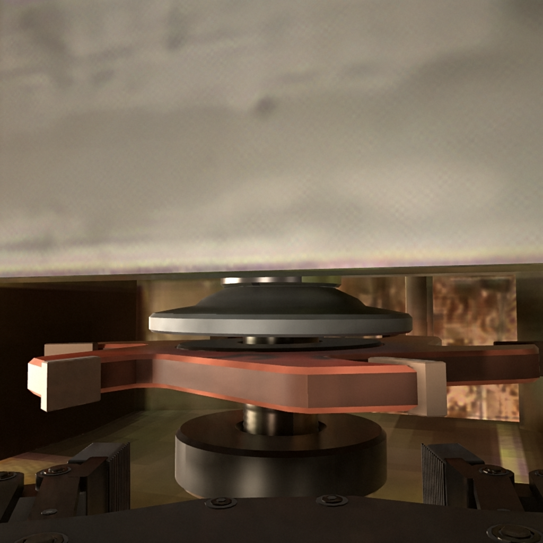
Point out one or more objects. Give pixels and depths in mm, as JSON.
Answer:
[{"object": "grey disc", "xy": [253, 301], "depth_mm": 162}]

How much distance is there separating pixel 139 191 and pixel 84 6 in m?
0.057

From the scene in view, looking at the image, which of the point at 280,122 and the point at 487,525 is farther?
the point at 280,122

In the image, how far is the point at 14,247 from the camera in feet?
0.532

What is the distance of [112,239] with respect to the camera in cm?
15.1

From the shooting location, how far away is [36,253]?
15.9 cm

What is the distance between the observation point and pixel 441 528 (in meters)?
0.073

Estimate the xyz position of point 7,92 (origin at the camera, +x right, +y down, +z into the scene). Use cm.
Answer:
(-7.8, -5.3, 16.7)

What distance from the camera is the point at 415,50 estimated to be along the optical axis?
126mm

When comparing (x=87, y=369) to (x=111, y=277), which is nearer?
(x=87, y=369)

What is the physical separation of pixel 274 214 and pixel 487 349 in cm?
7.0

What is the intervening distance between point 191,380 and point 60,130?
0.080 metres

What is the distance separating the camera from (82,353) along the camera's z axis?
157mm

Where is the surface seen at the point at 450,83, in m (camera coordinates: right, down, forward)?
(0.039, -0.041, 0.123)

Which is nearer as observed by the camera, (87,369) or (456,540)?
(456,540)

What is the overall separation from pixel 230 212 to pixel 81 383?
0.053 m

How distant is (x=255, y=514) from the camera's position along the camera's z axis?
7.9cm

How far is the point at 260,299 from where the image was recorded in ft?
0.532
